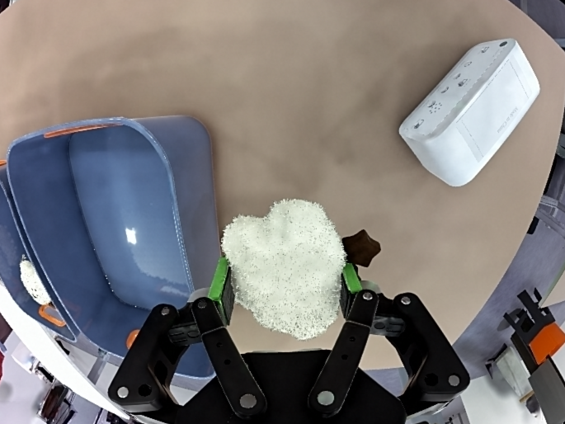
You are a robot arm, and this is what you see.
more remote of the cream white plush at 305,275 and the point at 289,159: The point at 289,159
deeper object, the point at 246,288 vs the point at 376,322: The point at 246,288
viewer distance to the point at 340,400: 62mm
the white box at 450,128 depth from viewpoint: 128mm
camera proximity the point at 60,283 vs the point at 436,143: The point at 436,143
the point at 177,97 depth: 188mm
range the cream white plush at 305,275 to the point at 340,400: 64mm
